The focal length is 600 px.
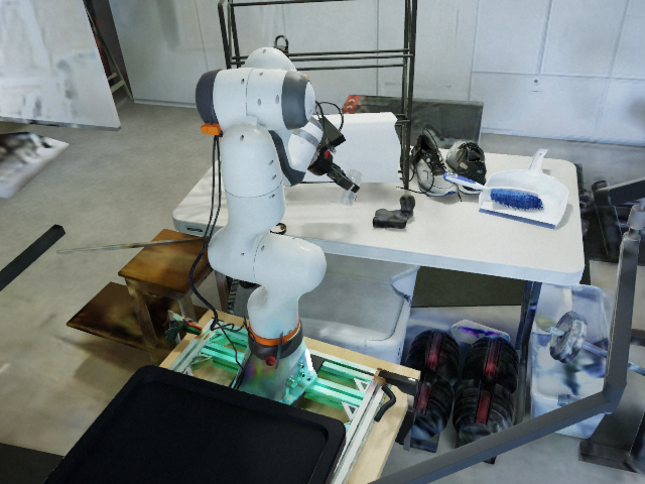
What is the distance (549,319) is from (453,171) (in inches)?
31.70

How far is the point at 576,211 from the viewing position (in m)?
1.78

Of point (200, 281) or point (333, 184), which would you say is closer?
point (333, 184)

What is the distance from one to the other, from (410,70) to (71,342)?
1.91 meters

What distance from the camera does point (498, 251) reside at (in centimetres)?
164.6

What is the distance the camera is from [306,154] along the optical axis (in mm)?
1445

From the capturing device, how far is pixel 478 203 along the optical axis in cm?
183.9

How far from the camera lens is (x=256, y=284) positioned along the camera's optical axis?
2.04m

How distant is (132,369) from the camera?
2499mm

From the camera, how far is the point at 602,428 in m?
2.17

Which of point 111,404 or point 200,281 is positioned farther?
point 200,281

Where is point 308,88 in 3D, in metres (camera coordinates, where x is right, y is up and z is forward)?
(-0.024, 0.273, 1.058)

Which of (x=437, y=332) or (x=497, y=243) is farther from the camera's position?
(x=437, y=332)

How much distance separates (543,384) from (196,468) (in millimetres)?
1439

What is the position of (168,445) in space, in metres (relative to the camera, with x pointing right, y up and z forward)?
(-0.288, -0.380, 1.117)

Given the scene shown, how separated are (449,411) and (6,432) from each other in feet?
5.48

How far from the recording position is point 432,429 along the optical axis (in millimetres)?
2019
